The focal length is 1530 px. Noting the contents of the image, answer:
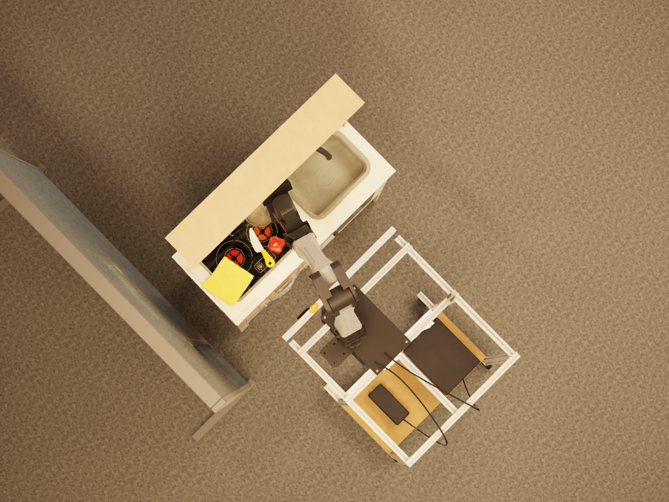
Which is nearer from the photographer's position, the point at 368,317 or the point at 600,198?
the point at 368,317

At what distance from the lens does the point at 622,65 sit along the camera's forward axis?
5303mm

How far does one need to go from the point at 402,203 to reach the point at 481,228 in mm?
282

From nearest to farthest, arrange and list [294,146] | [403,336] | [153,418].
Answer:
[294,146] → [403,336] → [153,418]

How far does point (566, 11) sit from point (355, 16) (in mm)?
736

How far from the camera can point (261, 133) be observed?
523.1cm

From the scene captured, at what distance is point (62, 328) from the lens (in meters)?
5.141

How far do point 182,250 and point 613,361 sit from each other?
1.809 m

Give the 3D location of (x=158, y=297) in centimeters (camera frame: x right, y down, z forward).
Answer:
(-57.3, 15.2, 495.4)

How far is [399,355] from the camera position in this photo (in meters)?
4.489

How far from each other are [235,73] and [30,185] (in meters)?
1.037

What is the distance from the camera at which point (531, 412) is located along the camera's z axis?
5175mm

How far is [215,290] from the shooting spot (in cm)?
448.5

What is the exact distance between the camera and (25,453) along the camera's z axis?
5.096 metres

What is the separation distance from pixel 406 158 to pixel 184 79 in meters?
0.809

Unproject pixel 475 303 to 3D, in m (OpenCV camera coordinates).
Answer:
(0.480, 0.177, 5.203)

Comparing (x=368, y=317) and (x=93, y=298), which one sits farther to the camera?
(x=93, y=298)

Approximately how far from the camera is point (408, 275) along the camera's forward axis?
5204 millimetres

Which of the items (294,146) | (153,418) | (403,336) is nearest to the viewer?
(294,146)

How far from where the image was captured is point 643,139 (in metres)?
5.281

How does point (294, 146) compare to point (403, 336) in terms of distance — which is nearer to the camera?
point (294, 146)

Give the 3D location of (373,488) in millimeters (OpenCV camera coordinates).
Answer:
(131, 798, 5130)

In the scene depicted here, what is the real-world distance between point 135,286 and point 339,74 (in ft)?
3.712
